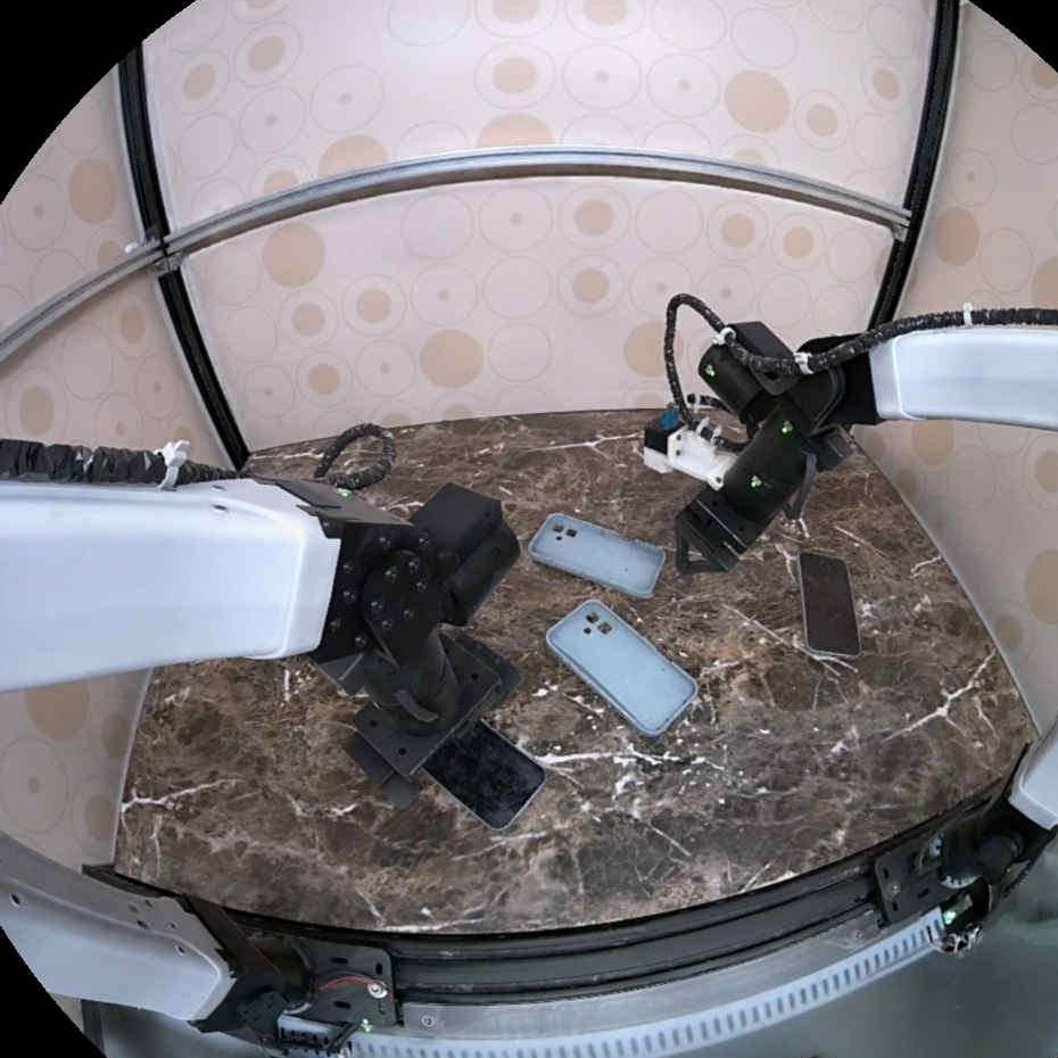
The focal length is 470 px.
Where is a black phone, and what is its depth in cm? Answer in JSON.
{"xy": [825, 571], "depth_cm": 53.2}
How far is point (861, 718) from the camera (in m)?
0.415
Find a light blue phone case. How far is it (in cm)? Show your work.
Location: (641, 572)
Opposite edges: (538, 532), (658, 576)
Apparent size = sqrt((658 - 538)^2 + (576 - 532)^2) = 128 px
Actual size ≈ 15.2 cm
Distance = focal length * actual size / apparent size = 470 * 15.2 / 128 = 55.8 cm
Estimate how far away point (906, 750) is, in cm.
38.8
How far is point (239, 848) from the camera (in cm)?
30.3
